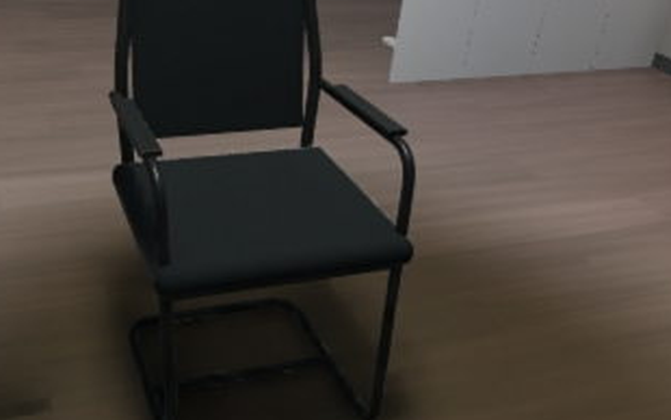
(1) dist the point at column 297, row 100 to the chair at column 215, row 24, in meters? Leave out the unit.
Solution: 0.28
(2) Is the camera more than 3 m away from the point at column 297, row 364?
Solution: No.
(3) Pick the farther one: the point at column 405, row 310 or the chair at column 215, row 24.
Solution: point at column 405, row 310
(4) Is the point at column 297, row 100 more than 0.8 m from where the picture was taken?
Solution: Yes.
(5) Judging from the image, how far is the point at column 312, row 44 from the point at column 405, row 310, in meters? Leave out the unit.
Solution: 0.79
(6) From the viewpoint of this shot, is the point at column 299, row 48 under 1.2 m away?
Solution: No.
